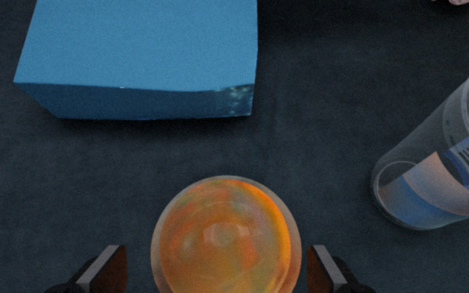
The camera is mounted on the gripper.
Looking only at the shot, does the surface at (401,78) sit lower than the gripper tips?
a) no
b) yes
a)
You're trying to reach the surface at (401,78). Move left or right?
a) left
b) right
b)
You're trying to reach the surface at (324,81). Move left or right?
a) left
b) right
b)
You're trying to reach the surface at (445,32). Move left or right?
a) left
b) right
b)
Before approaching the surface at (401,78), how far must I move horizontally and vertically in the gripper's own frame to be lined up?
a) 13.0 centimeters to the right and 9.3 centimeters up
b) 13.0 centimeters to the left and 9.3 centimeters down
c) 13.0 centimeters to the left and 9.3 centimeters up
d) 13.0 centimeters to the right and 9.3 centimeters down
a)
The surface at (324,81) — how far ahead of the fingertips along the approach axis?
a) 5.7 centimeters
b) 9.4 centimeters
b)
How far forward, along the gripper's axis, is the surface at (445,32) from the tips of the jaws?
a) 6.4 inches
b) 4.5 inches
b)
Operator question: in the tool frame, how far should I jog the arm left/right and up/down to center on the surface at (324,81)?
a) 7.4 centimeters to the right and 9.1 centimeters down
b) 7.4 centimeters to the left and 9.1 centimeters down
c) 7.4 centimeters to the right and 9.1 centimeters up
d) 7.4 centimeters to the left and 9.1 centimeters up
c)
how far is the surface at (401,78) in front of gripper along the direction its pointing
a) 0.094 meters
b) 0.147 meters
a)
